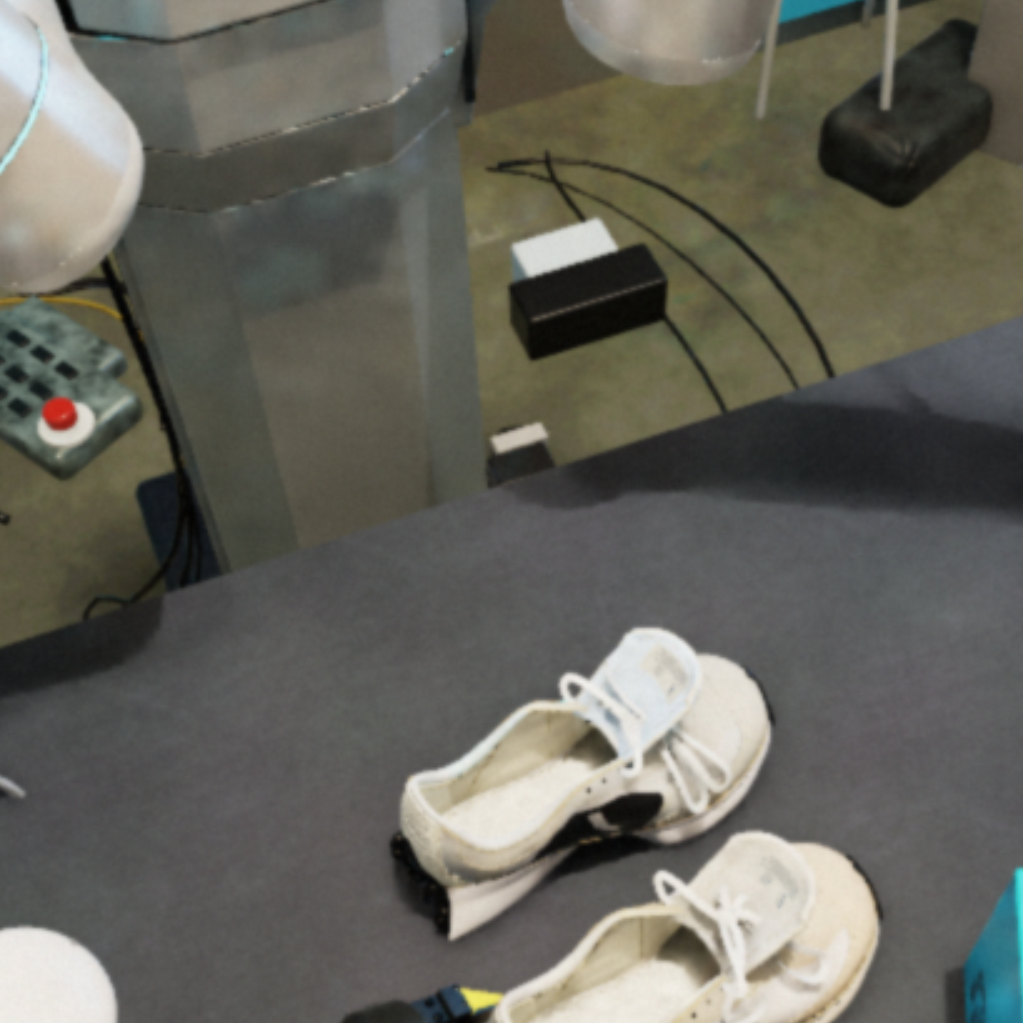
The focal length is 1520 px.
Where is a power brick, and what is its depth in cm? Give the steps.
Pixel: (624, 303)
Edges: (513, 325), (665, 277)
Size in the image = √((665 - 513)² + (325 - 277)²) = 159 px
Real size ≈ 25.3 cm
Depth = focal length · real size / size in the image = 1520 · 25.3 / 159 = 241.9 cm
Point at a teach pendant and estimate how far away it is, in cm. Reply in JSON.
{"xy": [78, 386], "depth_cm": 244.5}
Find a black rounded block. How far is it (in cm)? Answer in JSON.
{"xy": [896, 163], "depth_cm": 250.5}
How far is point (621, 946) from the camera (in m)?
0.97
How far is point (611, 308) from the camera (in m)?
2.44
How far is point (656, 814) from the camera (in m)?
1.02
